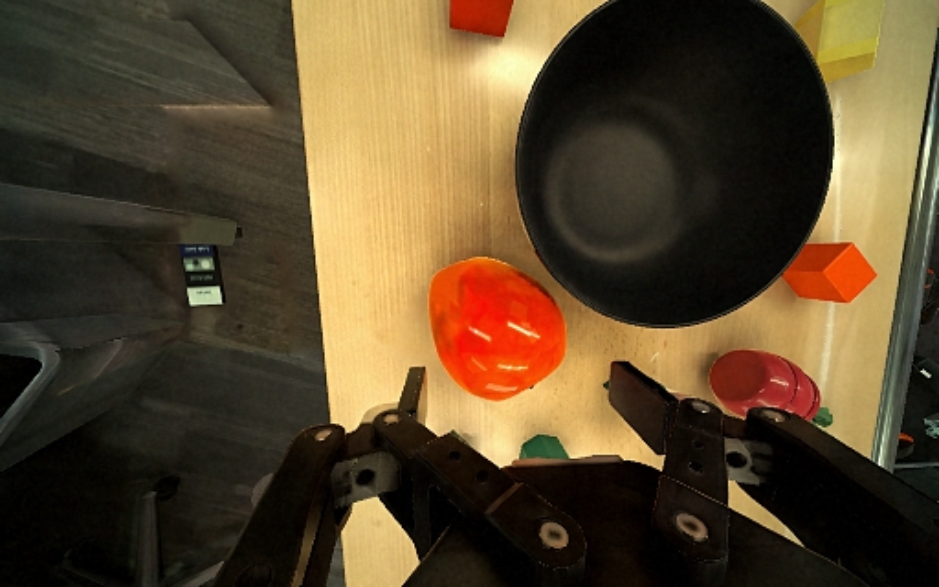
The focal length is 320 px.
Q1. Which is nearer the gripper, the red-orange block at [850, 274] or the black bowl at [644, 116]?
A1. black bowl

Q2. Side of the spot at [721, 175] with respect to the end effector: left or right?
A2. right

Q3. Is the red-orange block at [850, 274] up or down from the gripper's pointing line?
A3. up

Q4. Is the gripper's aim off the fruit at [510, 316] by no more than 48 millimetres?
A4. Yes

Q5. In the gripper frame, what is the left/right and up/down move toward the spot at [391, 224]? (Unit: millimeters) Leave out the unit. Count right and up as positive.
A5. [-71, +73]

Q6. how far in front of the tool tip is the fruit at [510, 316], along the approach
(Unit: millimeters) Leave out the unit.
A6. 7

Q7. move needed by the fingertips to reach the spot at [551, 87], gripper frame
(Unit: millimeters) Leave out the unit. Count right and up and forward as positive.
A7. [+27, +148, +46]

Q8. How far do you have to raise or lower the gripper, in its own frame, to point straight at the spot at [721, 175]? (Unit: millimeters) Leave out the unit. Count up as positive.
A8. +106

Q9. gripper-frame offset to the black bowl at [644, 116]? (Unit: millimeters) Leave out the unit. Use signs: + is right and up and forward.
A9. [+103, +146, +81]

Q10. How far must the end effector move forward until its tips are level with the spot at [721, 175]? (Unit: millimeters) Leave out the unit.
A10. 67

